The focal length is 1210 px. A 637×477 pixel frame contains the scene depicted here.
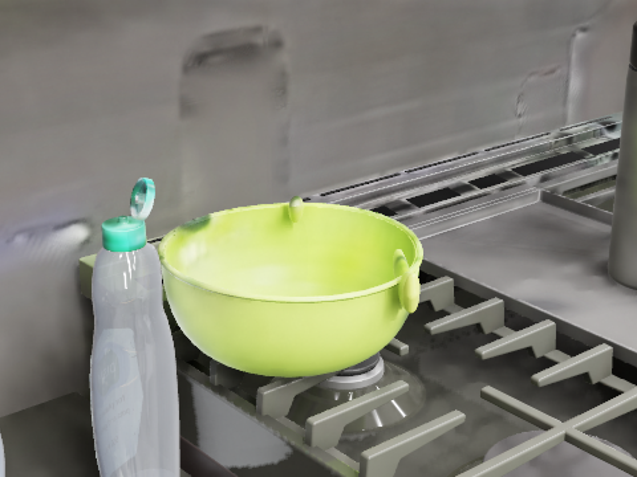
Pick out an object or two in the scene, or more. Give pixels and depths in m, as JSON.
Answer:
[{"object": "teal topped bottle", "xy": [129, 362], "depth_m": 0.846}, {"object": "stove grate", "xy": [588, 365], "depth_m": 0.914}, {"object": "green bowl", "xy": [360, 288], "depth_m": 0.981}]

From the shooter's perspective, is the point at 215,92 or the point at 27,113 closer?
the point at 27,113

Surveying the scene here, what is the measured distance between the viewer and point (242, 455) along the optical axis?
2.922ft

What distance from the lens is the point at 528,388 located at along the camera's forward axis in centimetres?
101.1

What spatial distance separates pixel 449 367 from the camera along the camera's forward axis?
1047mm

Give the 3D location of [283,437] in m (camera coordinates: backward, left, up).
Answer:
(-0.842, 0.024, -0.139)

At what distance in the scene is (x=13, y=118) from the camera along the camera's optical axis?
97.4cm

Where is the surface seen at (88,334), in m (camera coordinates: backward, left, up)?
(-1.078, 0.205, -0.086)

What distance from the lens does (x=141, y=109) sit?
1.049 metres

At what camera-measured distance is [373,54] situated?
3.952 feet

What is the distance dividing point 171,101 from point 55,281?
187 millimetres

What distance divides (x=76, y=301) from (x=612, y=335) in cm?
45.7

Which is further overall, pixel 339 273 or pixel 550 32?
pixel 550 32

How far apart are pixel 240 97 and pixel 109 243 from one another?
316 mm

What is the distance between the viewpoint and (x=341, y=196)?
118.3 cm

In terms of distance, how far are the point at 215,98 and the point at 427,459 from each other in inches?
15.31

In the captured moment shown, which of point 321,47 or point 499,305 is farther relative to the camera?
point 321,47

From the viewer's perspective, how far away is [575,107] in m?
1.435
